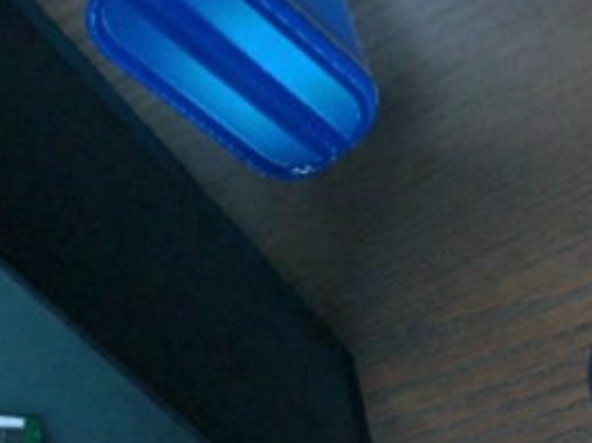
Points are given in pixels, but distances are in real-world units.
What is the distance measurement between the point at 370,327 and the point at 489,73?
0.084 meters

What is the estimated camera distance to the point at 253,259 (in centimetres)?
26.1

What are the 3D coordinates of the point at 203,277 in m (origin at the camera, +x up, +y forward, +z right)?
(-0.013, 0.228, -0.021)

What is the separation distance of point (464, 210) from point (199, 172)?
68 mm

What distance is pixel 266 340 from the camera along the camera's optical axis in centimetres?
24.5

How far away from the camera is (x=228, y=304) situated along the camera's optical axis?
0.234 m

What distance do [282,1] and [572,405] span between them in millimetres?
223

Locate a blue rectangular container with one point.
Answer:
[228, 55]

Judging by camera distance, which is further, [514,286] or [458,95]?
[514,286]

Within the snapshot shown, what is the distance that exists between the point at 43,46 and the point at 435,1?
0.083 m

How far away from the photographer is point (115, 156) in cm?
21.6

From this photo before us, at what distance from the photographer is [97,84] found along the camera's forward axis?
22.1cm

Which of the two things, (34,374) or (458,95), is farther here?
(458,95)

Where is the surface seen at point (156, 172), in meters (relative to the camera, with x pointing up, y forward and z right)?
(0.011, 0.232, -0.032)

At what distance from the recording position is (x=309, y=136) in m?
0.142

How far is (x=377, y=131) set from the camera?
0.242m

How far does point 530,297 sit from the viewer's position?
285 mm

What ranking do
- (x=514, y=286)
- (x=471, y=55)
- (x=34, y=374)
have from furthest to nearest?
1. (x=514, y=286)
2. (x=471, y=55)
3. (x=34, y=374)
